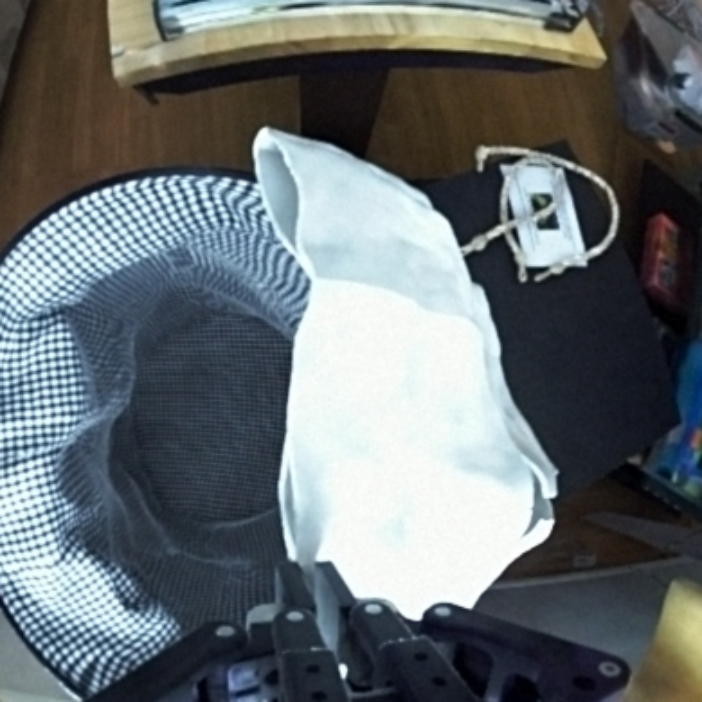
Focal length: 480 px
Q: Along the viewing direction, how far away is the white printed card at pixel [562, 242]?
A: Approximately 0.772 metres.
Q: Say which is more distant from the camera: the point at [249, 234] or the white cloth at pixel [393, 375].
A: Farther: the point at [249, 234]
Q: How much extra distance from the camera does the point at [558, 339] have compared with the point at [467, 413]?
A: Roughly 0.517 metres.
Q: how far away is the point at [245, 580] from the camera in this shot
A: The depth is 0.430 metres.
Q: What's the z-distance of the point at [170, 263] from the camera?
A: It's about 0.480 metres away.
